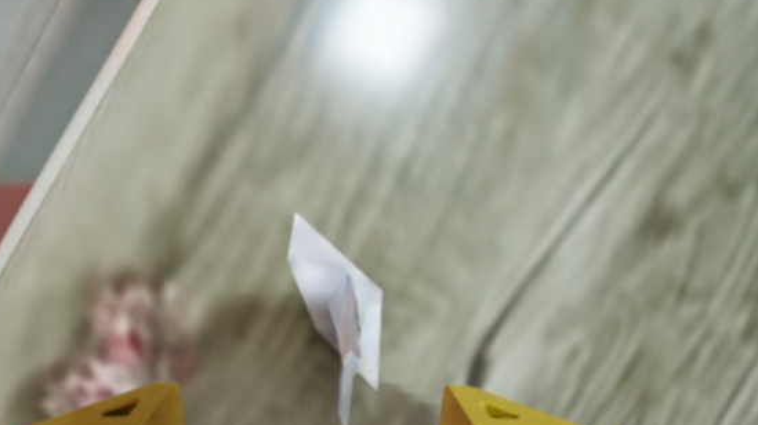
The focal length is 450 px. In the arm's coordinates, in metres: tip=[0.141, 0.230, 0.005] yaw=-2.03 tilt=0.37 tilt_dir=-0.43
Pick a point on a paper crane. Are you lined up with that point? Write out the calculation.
Paper crane: pixel (323, 290)
Going straight down, the gripper lands at: (316, 322)
Error right in the image: about 0.002 m
Error up in the image: about 0.010 m
Image right, in the arm's axes = (cos(yaw), sin(yaw)) = (cos(-2.03), sin(-2.03)) = (-0.443, -0.896)
Image up, in the arm's axes = (-sin(yaw), cos(yaw)) = (0.896, -0.443)
Move = error right * image right + error up * image up = 0.002 * (-0.443, -0.896) + 0.010 * (0.896, -0.443) = (0.008, -0.006) m
Target = tip + move = (0.141, 0.230) + (0.008, -0.006) = (0.149, 0.224) m
Distance to move = sqrt(0.008^2 + (-0.006)^2) = 0.010 m
Lined up (within 0.02 m)? 0.010 < 0.02, so yes
